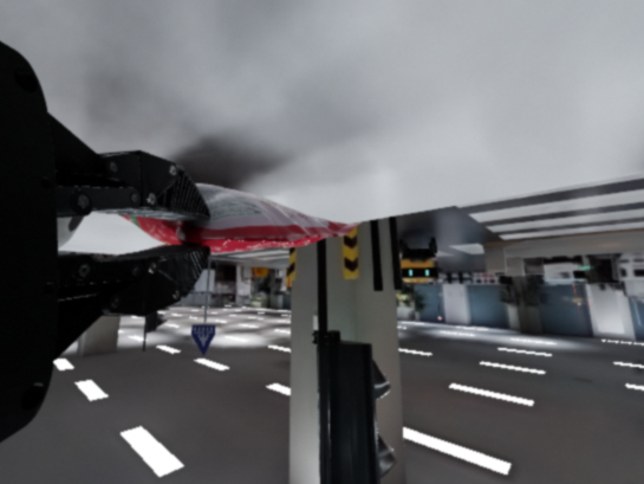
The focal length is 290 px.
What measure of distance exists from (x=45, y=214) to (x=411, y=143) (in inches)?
10.38

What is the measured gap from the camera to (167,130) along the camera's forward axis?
0.735 feet

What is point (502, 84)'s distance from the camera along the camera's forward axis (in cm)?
19.3

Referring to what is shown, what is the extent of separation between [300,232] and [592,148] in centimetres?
28.3

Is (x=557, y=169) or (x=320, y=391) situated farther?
(x=320, y=391)

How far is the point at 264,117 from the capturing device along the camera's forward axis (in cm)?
21.4

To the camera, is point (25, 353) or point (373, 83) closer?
point (25, 353)

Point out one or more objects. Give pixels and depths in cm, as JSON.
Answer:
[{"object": "red snack bag", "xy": [248, 224], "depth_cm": 19.9}]

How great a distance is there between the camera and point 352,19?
137 millimetres

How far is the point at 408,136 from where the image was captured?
253mm

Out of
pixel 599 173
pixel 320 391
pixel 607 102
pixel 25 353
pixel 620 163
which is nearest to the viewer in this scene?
pixel 25 353

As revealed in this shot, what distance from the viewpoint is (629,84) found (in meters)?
0.201

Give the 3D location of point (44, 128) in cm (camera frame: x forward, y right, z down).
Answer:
(6.0, -6.6, -2.7)

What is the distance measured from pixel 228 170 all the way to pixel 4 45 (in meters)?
0.266

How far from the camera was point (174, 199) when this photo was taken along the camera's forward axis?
14.1 cm

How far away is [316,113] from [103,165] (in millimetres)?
155

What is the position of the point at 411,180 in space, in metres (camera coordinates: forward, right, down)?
(0.359, 0.102, -0.077)

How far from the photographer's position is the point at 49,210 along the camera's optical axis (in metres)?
0.062
